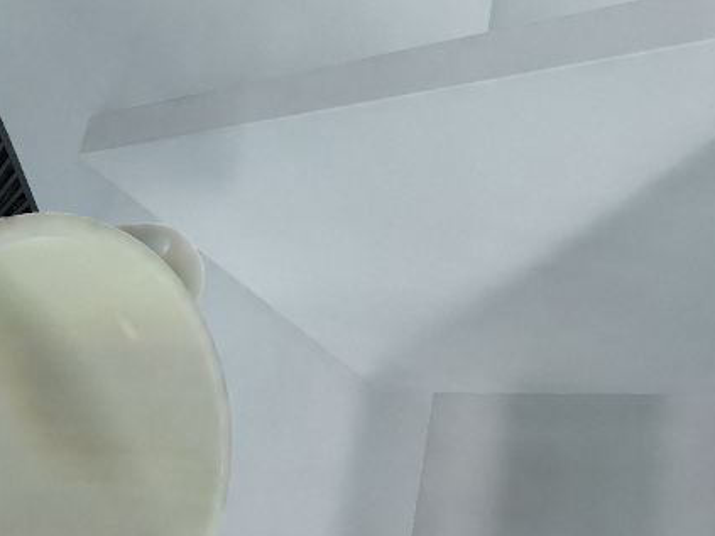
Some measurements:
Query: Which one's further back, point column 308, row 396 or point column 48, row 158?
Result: Point column 308, row 396.
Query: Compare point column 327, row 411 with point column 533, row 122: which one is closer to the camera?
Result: Point column 533, row 122.
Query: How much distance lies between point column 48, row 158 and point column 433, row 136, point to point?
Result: 13.2cm.
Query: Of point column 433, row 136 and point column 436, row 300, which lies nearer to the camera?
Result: Point column 433, row 136.
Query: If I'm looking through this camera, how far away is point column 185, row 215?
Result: 33.9cm.
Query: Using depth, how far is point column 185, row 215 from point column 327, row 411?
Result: 15.0cm.
